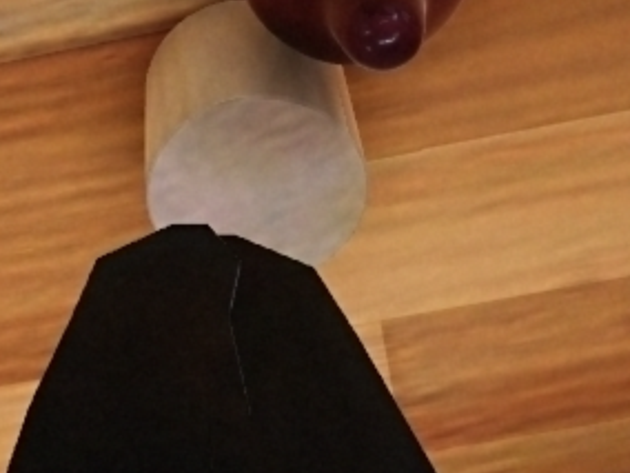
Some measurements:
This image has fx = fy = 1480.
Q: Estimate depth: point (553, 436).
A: Its depth is about 0.262 m.
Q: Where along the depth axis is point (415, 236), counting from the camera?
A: Around 0.236 m.
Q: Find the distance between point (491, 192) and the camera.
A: The camera is 0.233 m from point (491, 192).
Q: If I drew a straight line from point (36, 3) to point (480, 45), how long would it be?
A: They're about 0.065 m apart.
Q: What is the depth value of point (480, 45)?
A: 0.218 m, roughly.
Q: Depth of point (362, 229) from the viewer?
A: Point (362, 229) sits about 0.234 m away.
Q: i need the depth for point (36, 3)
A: Its depth is about 0.208 m.
